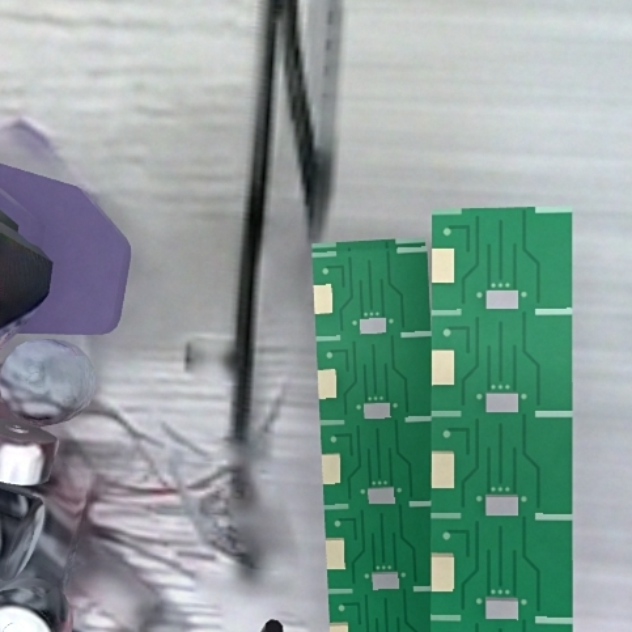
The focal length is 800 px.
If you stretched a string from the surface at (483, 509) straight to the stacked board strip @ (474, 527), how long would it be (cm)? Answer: My estimate is 0.5 cm.
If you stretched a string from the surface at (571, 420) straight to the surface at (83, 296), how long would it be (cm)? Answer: My estimate is 13.2 cm.
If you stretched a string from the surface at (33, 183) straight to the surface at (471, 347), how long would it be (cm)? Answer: My estimate is 12.9 cm.
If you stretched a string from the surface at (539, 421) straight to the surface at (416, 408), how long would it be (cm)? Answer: My estimate is 4.1 cm.
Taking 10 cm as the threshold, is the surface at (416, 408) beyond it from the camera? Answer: yes
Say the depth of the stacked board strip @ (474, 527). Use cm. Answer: The stacked board strip @ (474, 527) sits about 17.6 cm away.
